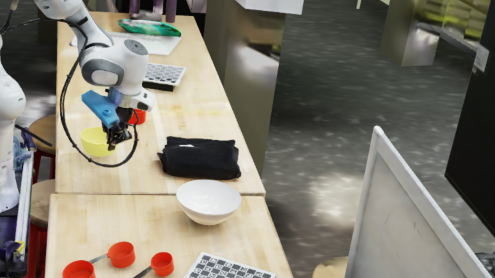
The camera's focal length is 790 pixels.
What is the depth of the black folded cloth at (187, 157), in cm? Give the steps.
Real span ≈ 23.9 cm
Opposite edges: (158, 156), (237, 160)
Span in pixels = sqrt((237 - 158)^2 + (160 - 156)^2) = 79 px
Depth = focal length * real span / span in pixels = 790 * 23.9 / 79 = 239.0 cm
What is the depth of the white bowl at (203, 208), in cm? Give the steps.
Real span ≈ 17.1 cm
Opposite edges: (177, 202), (241, 202)
Span in pixels = 241 - 177 = 64 px
Depth = focal length * real span / span in pixels = 790 * 17.1 / 64 = 211.1 cm
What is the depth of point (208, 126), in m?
2.650
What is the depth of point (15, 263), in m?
1.986
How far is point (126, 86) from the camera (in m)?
2.156
